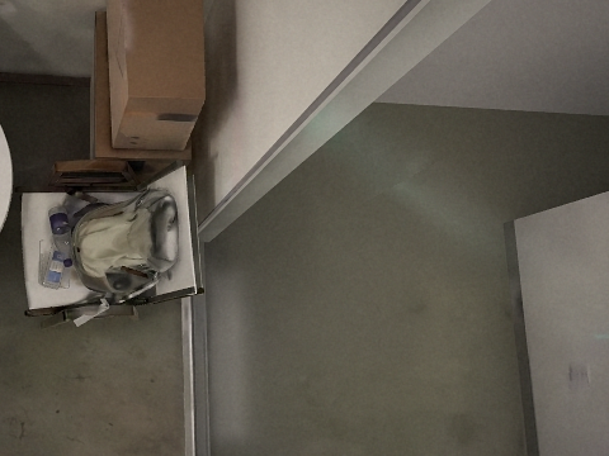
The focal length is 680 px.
Note to self: check how much farther the backpack at [140, 224] is from the camera than the carton at [149, 70]. [m]
0.41 m
What's the distance from my viewpoint to the chair at [91, 169] in m?
2.32 m
Does the surface at [90, 204] sit beyond the 5 m mark from the camera?
No
Give me the depth of the surface at [165, 223]. [m]
2.26 m
Out of the surface at [48, 158] and the surface at [28, 6], which is closer in?
The surface at [28, 6]
